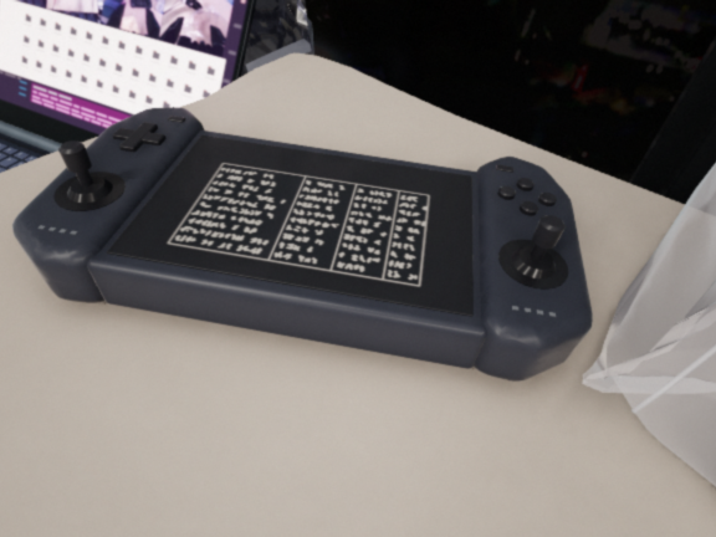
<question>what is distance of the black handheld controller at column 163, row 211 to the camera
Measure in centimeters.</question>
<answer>17 cm</answer>
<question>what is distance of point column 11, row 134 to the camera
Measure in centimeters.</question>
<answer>49 cm</answer>
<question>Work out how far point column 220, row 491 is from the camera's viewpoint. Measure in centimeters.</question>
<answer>13 cm</answer>
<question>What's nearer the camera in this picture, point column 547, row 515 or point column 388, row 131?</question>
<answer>point column 547, row 515</answer>
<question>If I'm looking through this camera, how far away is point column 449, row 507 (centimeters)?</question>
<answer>13 cm</answer>
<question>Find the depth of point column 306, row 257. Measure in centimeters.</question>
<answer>16 cm</answer>
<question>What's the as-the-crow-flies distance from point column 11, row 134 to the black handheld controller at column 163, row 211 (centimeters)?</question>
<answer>45 cm</answer>
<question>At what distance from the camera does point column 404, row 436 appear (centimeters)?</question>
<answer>15 cm</answer>
